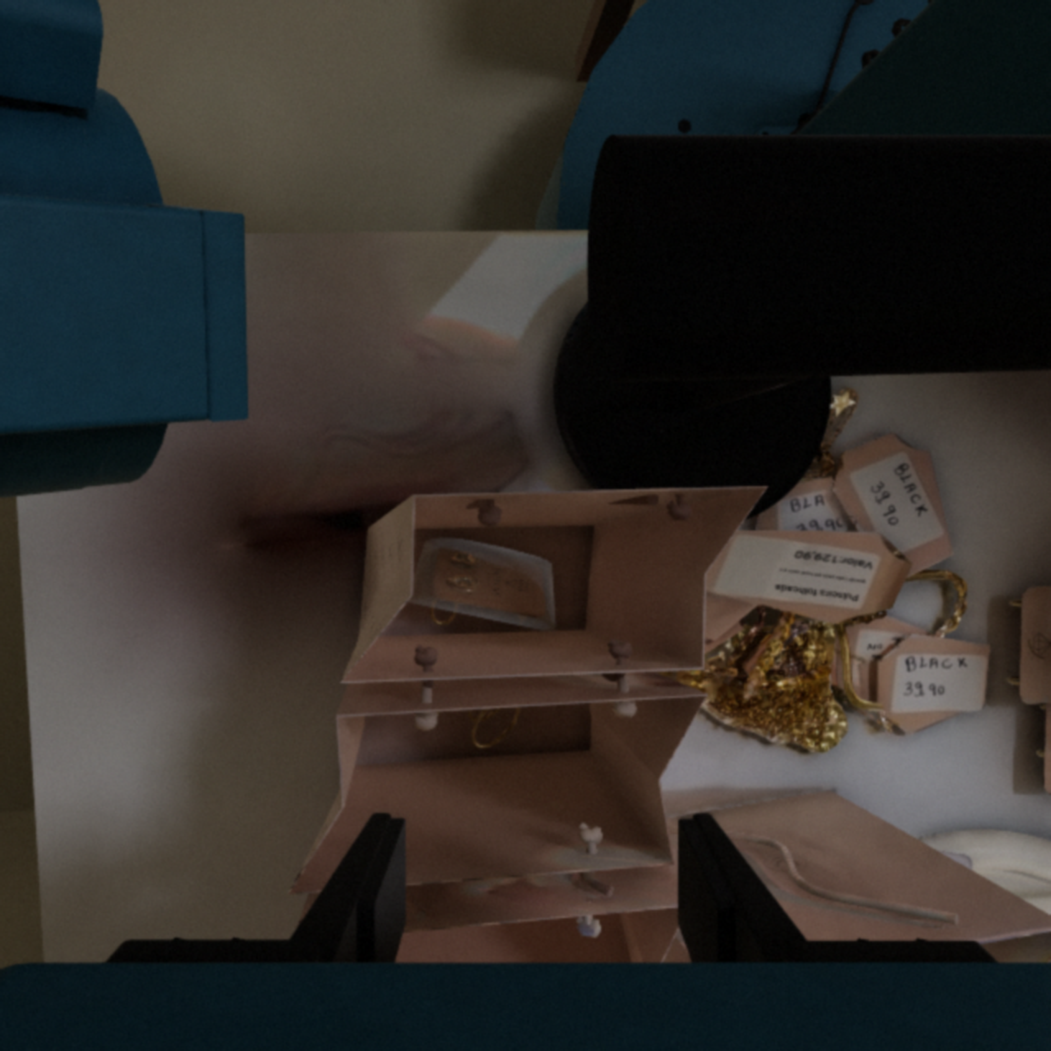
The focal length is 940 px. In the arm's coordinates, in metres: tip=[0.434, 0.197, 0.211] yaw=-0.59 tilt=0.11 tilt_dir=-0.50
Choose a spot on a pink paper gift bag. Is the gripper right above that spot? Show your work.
Pink paper gift bag: pixel (619, 570)
Going straight down, the gripper lands at: (489, 705)
Offset right in the picture ~ 0.046 m
Offset up in the picture ~ 0.051 m
Picture right, in the arm's axes = (cos(yaw), sin(yaw)) = (cos(-0.59), sin(-0.59)) = (0.831, -0.556)
Picture up, in the arm's axes = (-sin(yaw), cos(yaw)) = (0.556, 0.831)
Move = offset right * picture right + offset up * picture up = 0.046 * (0.831, -0.556) + 0.051 * (0.556, 0.831) = (0.067, 0.017) m
New position = tip + move = (0.434, 0.197) + (0.067, 0.017) = (0.501, 0.214) m
Distance to move = sqrt(0.067**2 + 0.017**2) = 0.069 m
Lined up (within 0.02 m)? 0.069 >= 0.02, so no
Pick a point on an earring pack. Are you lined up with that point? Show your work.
Earring pack: pixel (519, 590)
Going straight down, the gripper lands at: (489, 705)
Offset right in the picture ~ 0.012 m
Offset up in the picture ~ 0.042 m
Picture right, in the arm's axes = (cos(yaw), sin(yaw)) = (cos(-0.59), sin(-0.59)) = (0.831, -0.556)
Picture up, in the arm's axes = (-sin(yaw), cos(yaw)) = (0.556, 0.831)
Move = offset right * picture right + offset up * picture up = 0.012 * (0.831, -0.556) + 0.042 * (0.556, 0.831) = (0.033, 0.028) m
New position = tip + move = (0.434, 0.197) + (0.033, 0.028) = (0.467, 0.225) m
Distance to move = sqrt(0.033**2 + 0.028**2) = 0.043 m
Lined up (within 0.02 m)? 0.043 >= 0.02, so no
